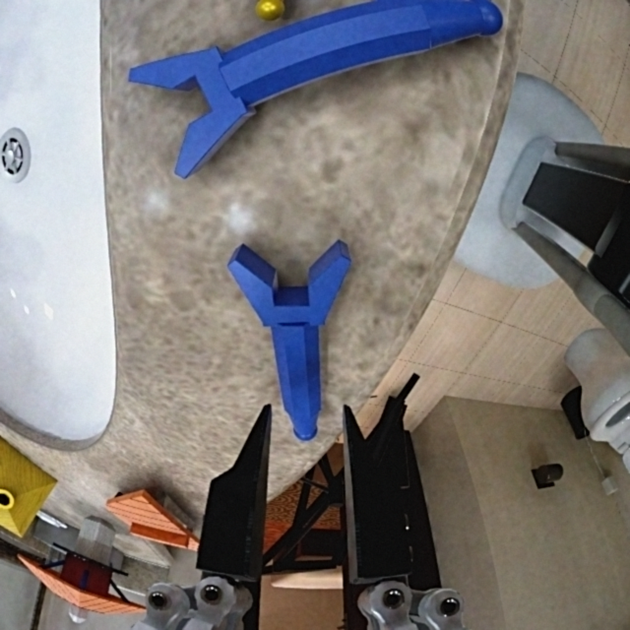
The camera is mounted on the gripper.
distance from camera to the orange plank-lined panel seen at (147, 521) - 0.22 m
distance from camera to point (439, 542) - 1.04 m
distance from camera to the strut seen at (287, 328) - 0.10 m
